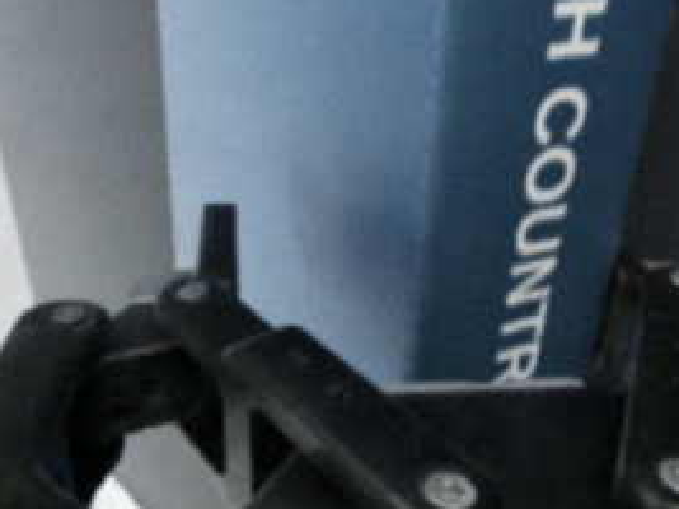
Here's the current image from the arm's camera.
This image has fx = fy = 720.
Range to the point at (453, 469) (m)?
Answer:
Approximately 0.077 m
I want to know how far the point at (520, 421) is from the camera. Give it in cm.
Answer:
Approximately 9.5 cm
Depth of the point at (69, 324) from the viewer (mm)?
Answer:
Approximately 106 mm
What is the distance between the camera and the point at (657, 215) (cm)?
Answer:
Approximately 18.4 cm
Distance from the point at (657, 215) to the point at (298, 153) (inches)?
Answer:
Approximately 3.6 in
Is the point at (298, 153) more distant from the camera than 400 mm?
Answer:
No
